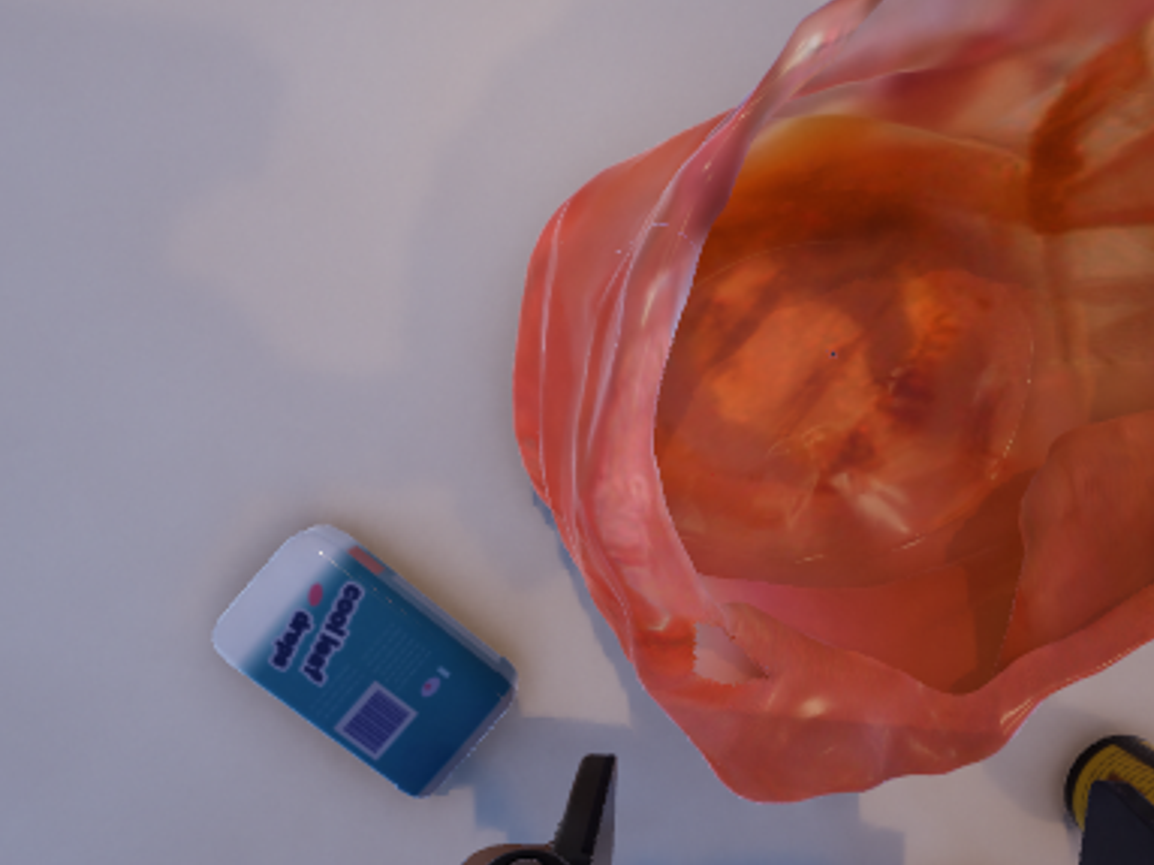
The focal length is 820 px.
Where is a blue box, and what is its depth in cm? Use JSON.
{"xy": [366, 616], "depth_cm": 29.7}
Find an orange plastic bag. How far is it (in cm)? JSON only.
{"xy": [1068, 167], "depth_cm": 28.2}
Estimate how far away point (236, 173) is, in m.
0.305
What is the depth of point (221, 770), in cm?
33.1
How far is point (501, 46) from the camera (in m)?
0.311
